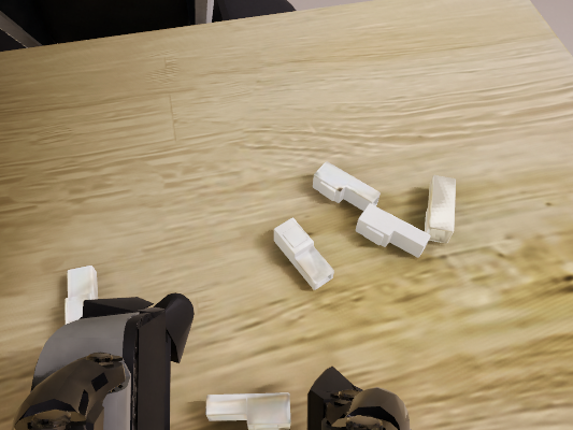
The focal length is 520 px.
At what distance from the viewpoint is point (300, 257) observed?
0.189m

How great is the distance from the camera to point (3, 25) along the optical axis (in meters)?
0.499

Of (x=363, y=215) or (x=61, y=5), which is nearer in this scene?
(x=363, y=215)

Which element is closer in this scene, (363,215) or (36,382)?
(36,382)

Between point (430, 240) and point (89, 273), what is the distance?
12.7cm

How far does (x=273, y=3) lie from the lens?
90.1 cm

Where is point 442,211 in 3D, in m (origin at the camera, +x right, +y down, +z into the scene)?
(0.059, -0.001, 0.197)

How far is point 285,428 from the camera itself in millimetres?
161

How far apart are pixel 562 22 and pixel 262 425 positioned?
1.582 meters

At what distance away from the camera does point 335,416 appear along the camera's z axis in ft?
0.320

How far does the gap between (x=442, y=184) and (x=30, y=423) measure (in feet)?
0.560

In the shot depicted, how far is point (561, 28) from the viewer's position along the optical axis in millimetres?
1403

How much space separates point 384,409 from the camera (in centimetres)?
7.5

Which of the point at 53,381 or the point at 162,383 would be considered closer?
the point at 53,381

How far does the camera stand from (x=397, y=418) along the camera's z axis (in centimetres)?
7.4

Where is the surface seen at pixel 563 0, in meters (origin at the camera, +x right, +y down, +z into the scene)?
(0.777, -0.601, 1.468)

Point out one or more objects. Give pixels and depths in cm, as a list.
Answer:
- white plastic connector [225, 409]: 15.7 cm
